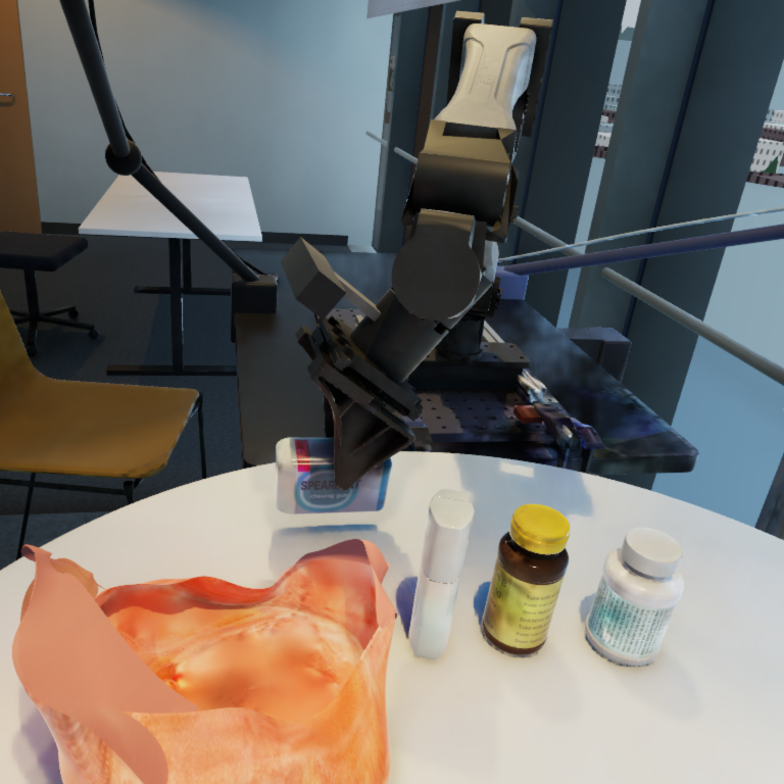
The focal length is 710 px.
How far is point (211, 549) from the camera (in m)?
0.596
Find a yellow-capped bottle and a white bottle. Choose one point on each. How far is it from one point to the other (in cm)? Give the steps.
Yellow-capped bottle: at (517, 610), depth ≈ 50.2 cm
White bottle: at (642, 598), depth ≈ 49.4 cm
Offset across the image ≈ 8.7 cm
Depth offset = 50.2 − 49.4 = 0.8 cm
Total distance = √(offset across the image² + depth offset²) = √(8.7² + 0.8²) = 8.7 cm
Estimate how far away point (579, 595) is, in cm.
58.8
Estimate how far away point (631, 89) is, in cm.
200.9
